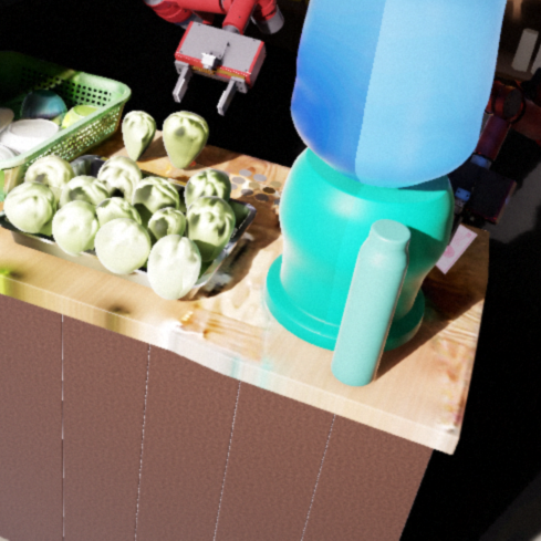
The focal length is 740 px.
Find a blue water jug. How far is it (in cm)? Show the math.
Pixel: (424, 73)
Edges: (303, 27), (497, 49)
Span in the image = sqrt((497 - 303)^2 + (49 - 27)^2) = 195 px
Actual span ≈ 24.0 cm
Distance = focal length * actual span / span in the image = 740 * 24.0 / 195 = 91.1 cm
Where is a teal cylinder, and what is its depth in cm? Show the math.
Pixel: (362, 363)
Edges: (348, 296), (394, 310)
Span in the image = sqrt((394 - 348)^2 + (310 - 296)^2) = 48 px
Actual span ≈ 6.3 cm
Distance = focal length * actual span / span in the image = 740 * 6.3 / 48 = 97.1 cm
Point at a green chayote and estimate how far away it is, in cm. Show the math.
Pixel: (164, 261)
Edges: (163, 297), (183, 236)
Span in the image = sqrt((183 - 163)^2 + (297 - 236)^2) = 64 px
Actual span ≈ 9.1 cm
Distance = focal length * actual span / span in the image = 740 * 9.1 / 64 = 105.2 cm
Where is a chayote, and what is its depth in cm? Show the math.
Pixel: (117, 247)
Edges: (122, 217), (122, 274)
Span in the image = 274 - 217 = 57 px
Actual span ≈ 8.1 cm
Distance = focal length * actual span / span in the image = 740 * 8.1 / 57 = 105.2 cm
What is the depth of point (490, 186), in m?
1.350
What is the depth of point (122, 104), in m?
1.442
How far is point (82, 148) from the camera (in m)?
1.383
